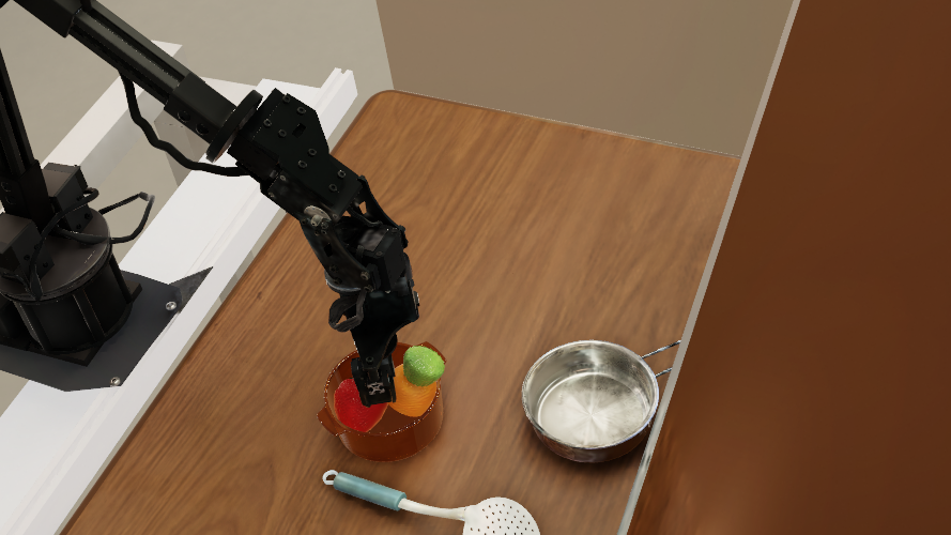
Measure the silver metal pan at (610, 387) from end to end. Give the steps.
True size ≈ 9.5 cm
Endpoints: (522, 401), (657, 401)
Apparent size = 657 − 522 = 135 px
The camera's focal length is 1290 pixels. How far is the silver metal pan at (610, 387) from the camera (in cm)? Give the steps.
Depth = focal length × true size ÷ apparent size = 1290 × 9.5 ÷ 135 = 90.8 cm
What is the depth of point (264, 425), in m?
0.976
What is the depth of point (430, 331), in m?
1.018
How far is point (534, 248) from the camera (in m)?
1.065
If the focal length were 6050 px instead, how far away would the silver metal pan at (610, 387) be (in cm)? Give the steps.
Depth = focal length × true size ÷ apparent size = 6050 × 9.5 ÷ 135 = 425.7 cm
